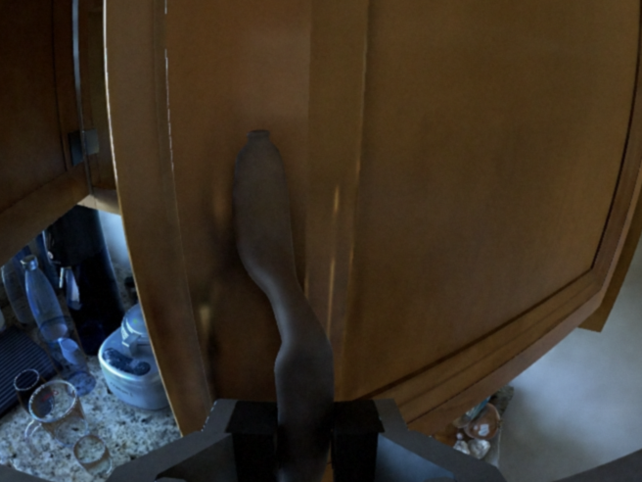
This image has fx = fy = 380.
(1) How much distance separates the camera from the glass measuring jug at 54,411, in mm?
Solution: roughly 630 mm
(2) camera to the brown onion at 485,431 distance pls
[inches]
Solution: roughly 25.3 in
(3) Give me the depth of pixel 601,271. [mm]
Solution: roughly 247 mm
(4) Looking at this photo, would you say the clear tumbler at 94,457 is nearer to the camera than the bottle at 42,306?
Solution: yes
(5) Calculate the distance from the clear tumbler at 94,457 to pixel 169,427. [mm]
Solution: roughly 184 mm
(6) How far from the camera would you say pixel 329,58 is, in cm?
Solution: roughly 7.2 cm
